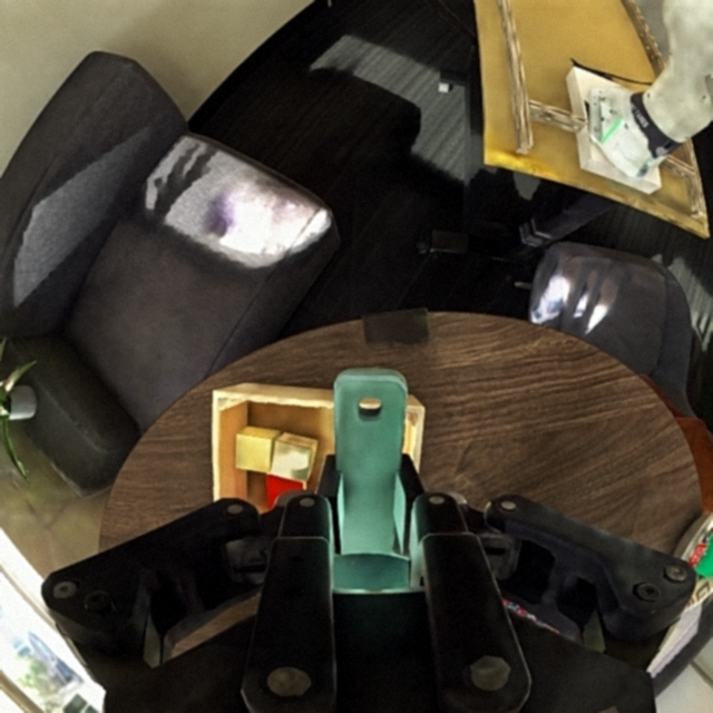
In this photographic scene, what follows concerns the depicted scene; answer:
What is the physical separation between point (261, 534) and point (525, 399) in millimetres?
246

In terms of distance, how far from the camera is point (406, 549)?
9.6 centimetres

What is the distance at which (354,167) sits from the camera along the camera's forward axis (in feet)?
4.210

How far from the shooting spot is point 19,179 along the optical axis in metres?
0.584

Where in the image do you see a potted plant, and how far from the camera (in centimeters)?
[21, 404], 67.5 centimeters

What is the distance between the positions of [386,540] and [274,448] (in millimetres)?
141

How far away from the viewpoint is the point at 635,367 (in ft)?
2.981

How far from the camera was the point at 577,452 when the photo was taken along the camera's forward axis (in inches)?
10.37

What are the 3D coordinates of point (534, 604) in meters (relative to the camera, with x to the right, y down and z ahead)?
(0.045, 0.062, 0.067)

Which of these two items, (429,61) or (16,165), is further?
(429,61)

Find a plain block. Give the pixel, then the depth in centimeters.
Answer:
[254, 445], 24.3 centimeters

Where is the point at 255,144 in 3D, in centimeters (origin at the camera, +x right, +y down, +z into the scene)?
(-43.1, -90.8, 129.9)

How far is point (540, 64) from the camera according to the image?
0.534 metres

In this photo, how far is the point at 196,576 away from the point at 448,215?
4.584ft

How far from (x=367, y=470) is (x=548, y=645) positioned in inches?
3.21

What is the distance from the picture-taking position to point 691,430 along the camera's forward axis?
600mm

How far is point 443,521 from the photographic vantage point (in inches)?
2.98

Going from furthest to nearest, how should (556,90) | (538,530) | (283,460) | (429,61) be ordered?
(429,61) > (556,90) > (283,460) > (538,530)

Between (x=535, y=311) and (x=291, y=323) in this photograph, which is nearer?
(x=535, y=311)
